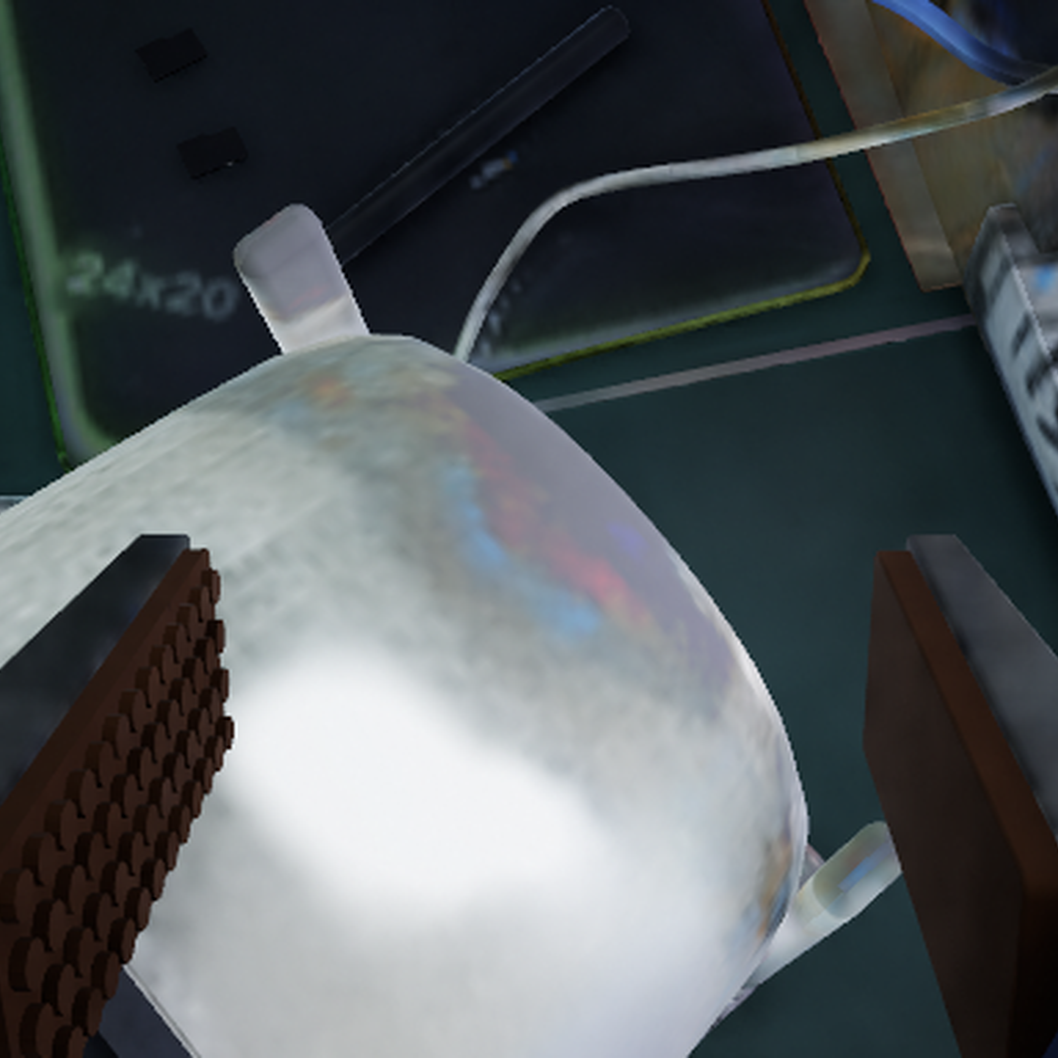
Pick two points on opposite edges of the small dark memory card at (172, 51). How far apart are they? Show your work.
Real size ≈ 1.5 cm
Opposite edges: (144, 66), (198, 39)
Size in the image = √((198 - 144)² + (66 - 39)²) = 60 px
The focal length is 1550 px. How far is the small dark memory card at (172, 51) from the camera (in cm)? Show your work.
Depth = focal length · real size / size in the image = 1550 · 1.5 / 60 = 38.8 cm
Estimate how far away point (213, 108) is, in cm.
38.5
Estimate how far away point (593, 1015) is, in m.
0.161
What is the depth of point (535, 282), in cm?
36.8
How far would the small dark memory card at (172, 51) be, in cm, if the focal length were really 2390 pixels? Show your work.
Depth = focal length · real size / size in the image = 2390 · 1.5 / 60 = 59.8 cm
